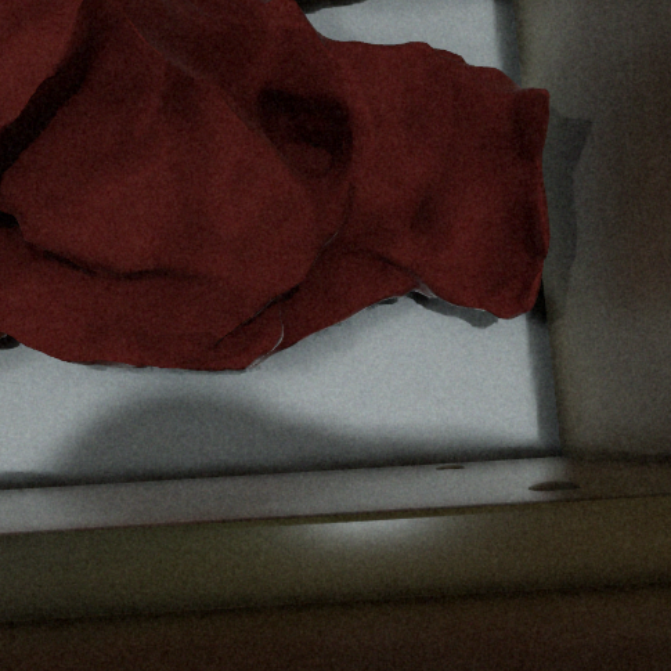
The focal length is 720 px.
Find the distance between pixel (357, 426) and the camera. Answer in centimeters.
23.8 cm.
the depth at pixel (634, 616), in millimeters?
85 mm.
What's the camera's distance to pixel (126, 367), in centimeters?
21.4 cm.
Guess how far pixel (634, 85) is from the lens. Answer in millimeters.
177 mm.
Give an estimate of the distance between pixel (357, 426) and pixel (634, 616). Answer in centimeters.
15.5 cm.
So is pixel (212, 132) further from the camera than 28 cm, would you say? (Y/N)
N.
